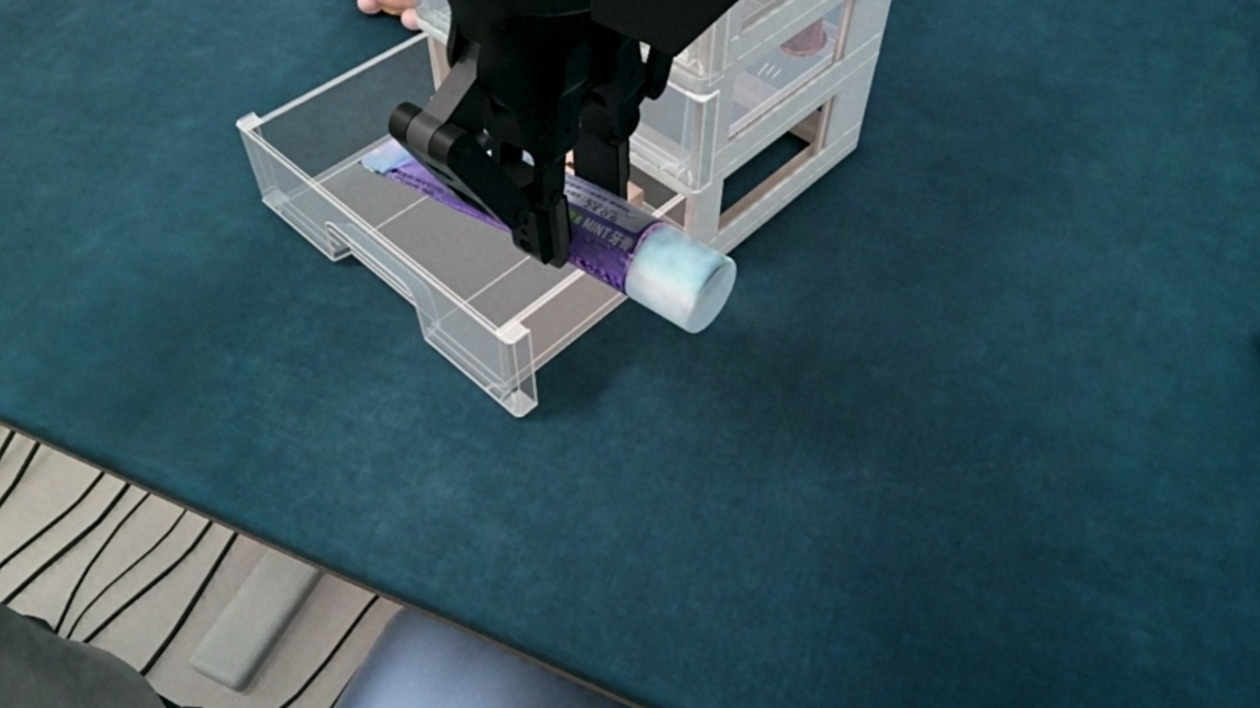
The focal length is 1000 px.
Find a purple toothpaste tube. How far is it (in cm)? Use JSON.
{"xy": [615, 234], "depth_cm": 37.3}
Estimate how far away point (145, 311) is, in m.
0.51
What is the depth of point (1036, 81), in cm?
64.7
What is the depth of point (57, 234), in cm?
54.6
